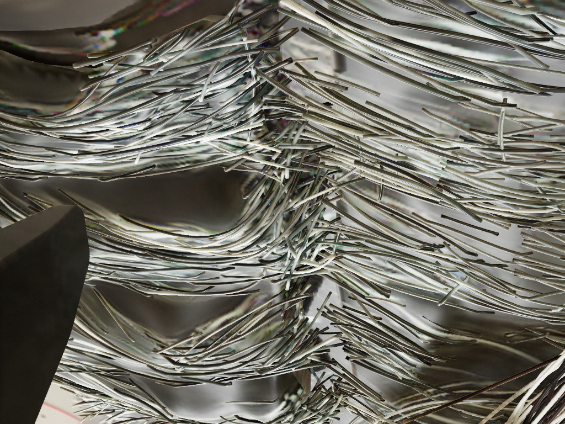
the spot at pixel (256, 187) camera depth = 312 millimetres
the spot at pixel (166, 403)-the spot at pixel (204, 351) closer to camera = The spot at pixel (204, 351)
camera range to the spot at pixel (483, 9) = 249 millimetres
